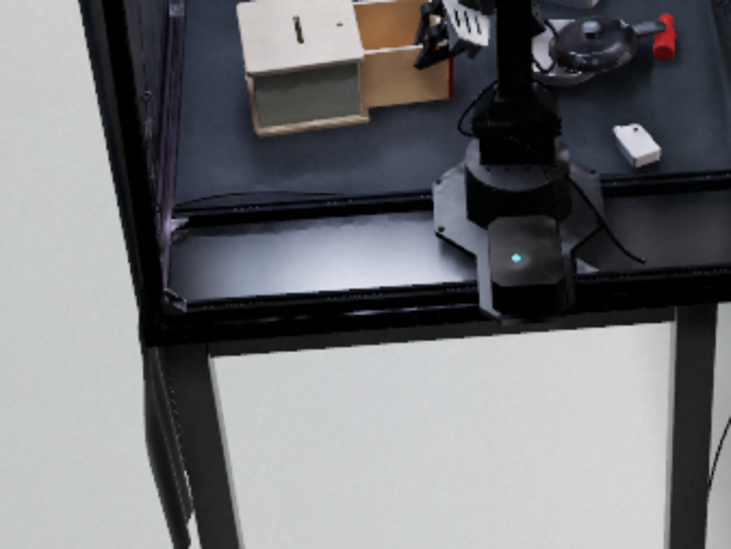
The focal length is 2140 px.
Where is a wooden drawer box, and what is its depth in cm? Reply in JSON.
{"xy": [285, 59], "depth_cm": 267.6}
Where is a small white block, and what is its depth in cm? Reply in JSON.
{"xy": [649, 150], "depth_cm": 267.2}
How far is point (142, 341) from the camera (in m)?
2.473
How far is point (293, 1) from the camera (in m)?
2.770
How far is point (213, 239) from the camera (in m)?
2.586
